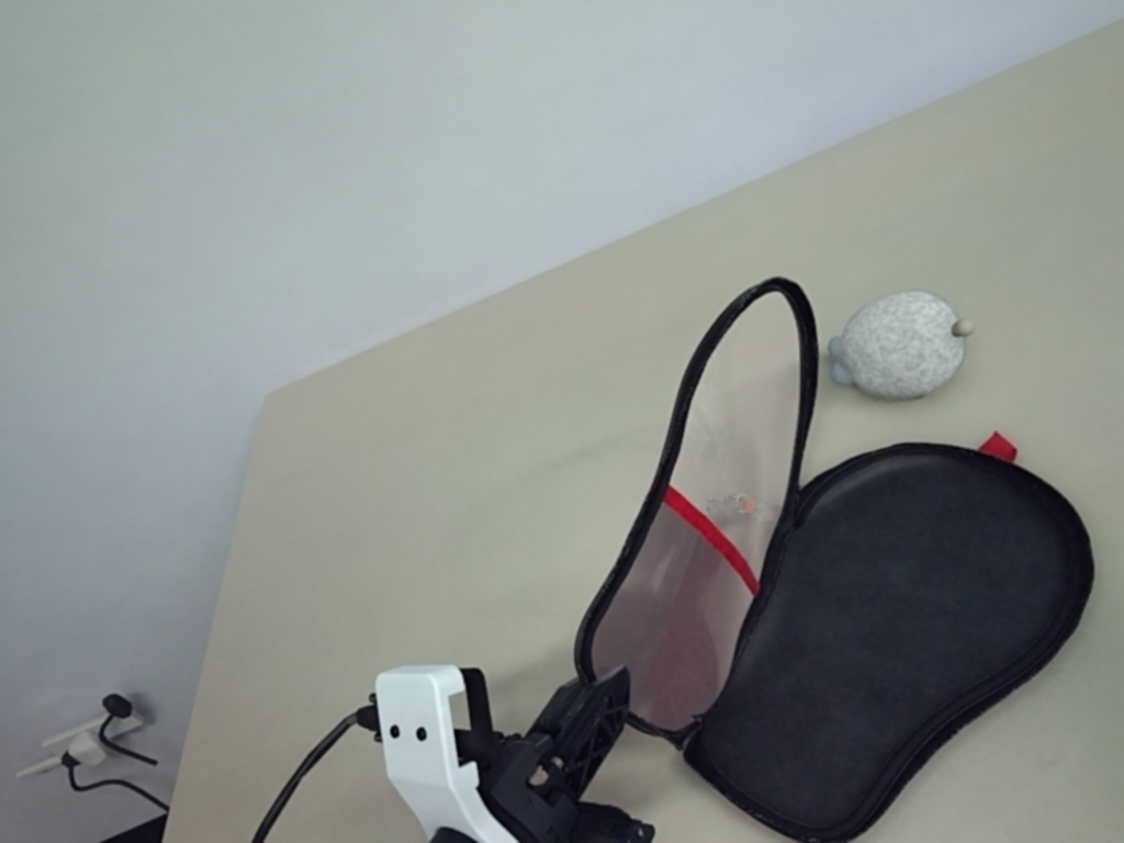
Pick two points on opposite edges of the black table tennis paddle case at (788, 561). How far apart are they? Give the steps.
Physical span ≈ 21.7 cm
Endpoints: (658, 464), (989, 710)
Span in pixels = √((989 - 658)² + (710 - 464)²) = 412 px
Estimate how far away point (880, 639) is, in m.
0.452
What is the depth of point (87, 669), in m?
1.181
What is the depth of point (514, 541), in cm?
62.4
